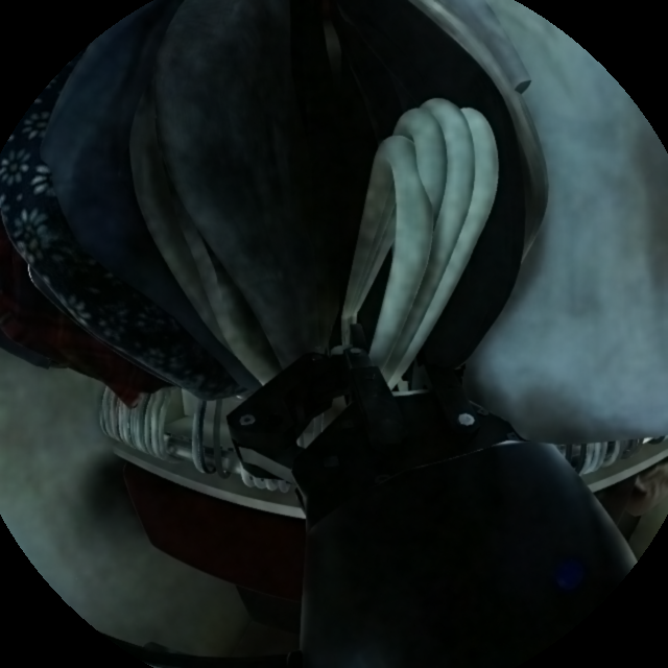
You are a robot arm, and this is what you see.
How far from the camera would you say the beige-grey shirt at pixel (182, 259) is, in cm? ~7.3 cm.
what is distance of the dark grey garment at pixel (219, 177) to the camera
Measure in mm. ~59 mm.
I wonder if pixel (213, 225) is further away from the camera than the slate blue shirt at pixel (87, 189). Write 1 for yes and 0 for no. 1
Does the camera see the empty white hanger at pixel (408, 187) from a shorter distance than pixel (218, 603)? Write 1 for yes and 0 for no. 1
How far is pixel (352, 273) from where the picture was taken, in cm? ~21.3 cm.
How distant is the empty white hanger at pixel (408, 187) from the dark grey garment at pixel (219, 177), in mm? ~50 mm.
